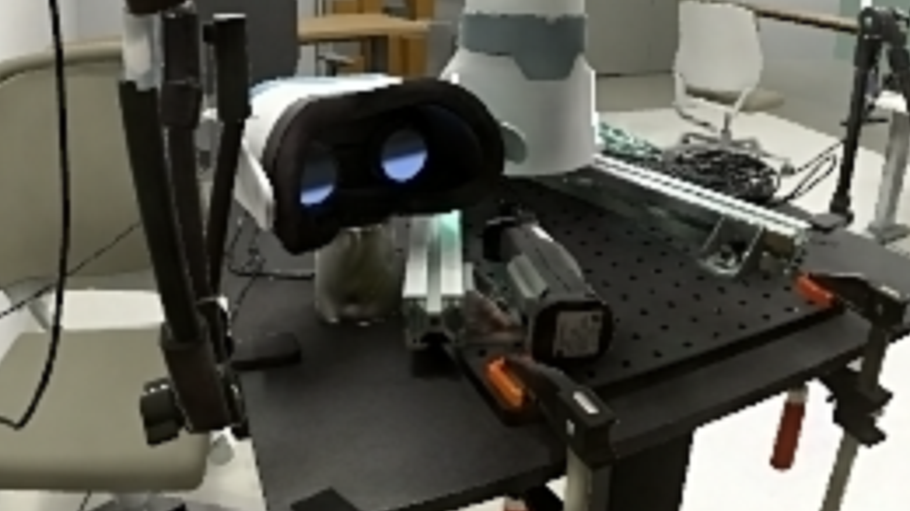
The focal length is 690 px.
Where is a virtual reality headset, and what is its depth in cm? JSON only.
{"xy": [309, 190], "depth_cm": 44.0}
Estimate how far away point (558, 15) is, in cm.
59.1
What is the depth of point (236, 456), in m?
1.338
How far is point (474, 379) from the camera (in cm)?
41.7
